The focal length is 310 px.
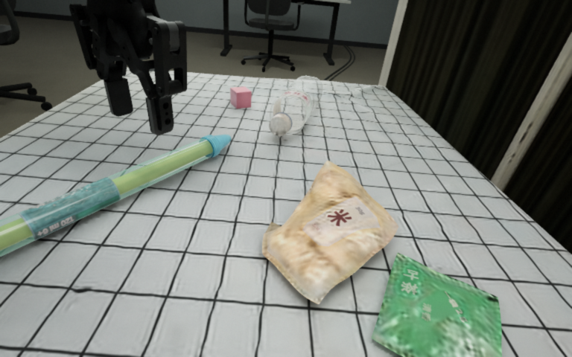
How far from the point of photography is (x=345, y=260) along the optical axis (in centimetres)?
26.0

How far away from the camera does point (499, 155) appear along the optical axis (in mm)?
847

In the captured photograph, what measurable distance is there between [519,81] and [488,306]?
0.752m

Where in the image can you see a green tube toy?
(150, 172)

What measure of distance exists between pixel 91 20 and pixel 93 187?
15.4 centimetres

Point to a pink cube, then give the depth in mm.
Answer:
[242, 101], 600 mm

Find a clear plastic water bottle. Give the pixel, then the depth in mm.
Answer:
[296,105], 489 mm

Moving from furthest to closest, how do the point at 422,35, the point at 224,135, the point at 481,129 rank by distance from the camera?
the point at 422,35
the point at 481,129
the point at 224,135

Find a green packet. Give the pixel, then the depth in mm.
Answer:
[435, 320], 236 mm

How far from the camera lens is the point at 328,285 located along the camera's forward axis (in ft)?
0.812

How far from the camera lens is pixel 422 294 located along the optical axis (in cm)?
25.5

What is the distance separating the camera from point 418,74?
105.0cm

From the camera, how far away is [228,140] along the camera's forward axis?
44.5 centimetres

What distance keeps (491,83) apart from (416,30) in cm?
32.9

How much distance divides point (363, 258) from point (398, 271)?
3.5 cm

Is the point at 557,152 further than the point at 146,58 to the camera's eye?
Yes

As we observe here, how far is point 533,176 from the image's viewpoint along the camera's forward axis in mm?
721

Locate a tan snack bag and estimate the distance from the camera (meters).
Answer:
[339, 214], 0.290 meters

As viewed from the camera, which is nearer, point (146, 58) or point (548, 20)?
point (146, 58)

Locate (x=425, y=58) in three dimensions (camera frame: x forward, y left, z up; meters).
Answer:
(1.015, -0.462, 0.398)

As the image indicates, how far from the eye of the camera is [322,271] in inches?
9.87

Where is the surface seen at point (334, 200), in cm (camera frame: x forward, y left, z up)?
(30.2, -4.8, -2.2)
